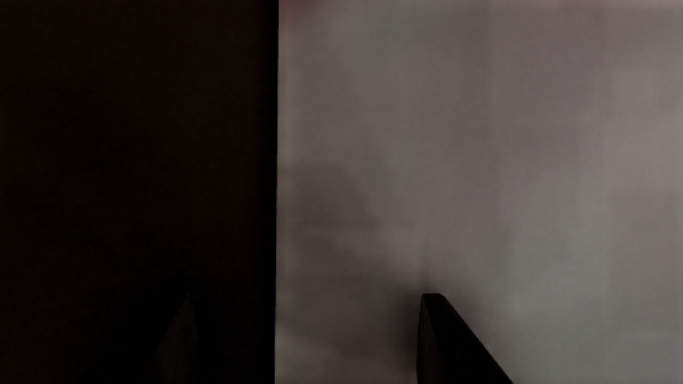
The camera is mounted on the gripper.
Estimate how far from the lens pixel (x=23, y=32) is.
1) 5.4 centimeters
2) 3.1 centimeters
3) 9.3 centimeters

3

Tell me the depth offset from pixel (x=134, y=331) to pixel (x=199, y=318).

2.3 centimeters

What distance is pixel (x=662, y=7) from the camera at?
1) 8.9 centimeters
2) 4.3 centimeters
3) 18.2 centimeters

1

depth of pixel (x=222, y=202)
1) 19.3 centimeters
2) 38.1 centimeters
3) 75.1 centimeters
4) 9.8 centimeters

4

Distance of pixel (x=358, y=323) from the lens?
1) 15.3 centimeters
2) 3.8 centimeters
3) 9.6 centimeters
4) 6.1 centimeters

3

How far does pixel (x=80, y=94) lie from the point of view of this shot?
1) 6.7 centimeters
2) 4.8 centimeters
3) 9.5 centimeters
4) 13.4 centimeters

3

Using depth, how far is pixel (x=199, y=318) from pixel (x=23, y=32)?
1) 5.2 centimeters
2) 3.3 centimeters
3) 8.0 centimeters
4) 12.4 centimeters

1

